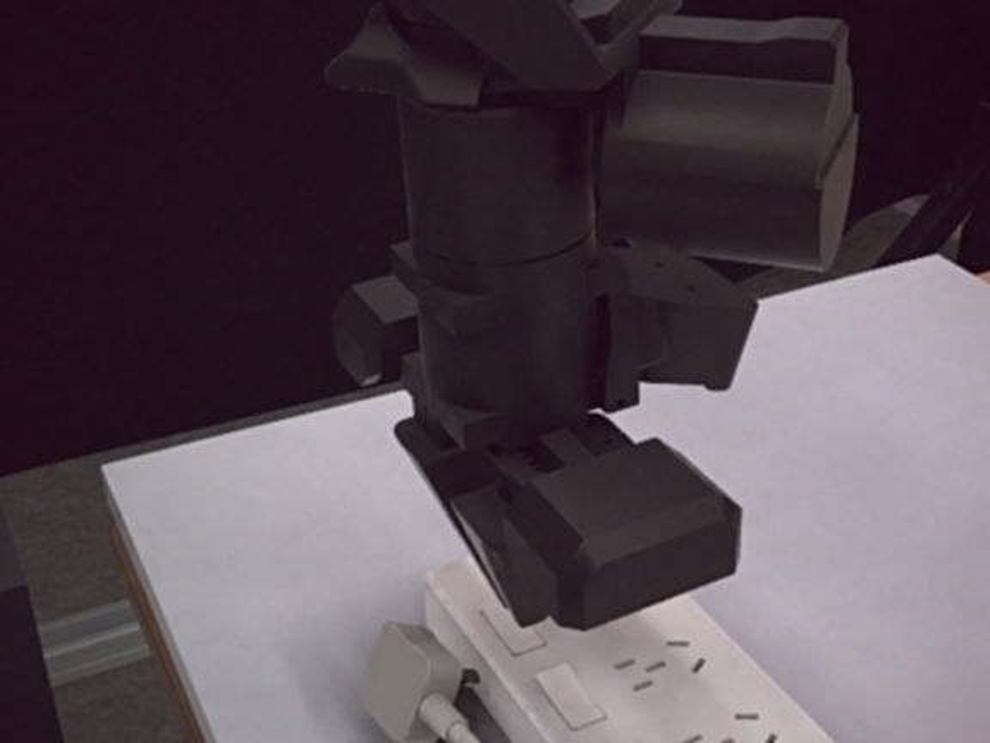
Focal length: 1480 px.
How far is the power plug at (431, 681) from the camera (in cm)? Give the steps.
True size ≈ 4.4 cm
Edges: (360, 681), (479, 681)
Apparent size = 479 − 360 = 119 px
Depth = focal length × true size ÷ apparent size = 1480 × 4.4 ÷ 119 = 54.7 cm
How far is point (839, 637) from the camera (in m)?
0.580
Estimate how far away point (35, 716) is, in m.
0.660
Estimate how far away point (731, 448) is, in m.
0.700
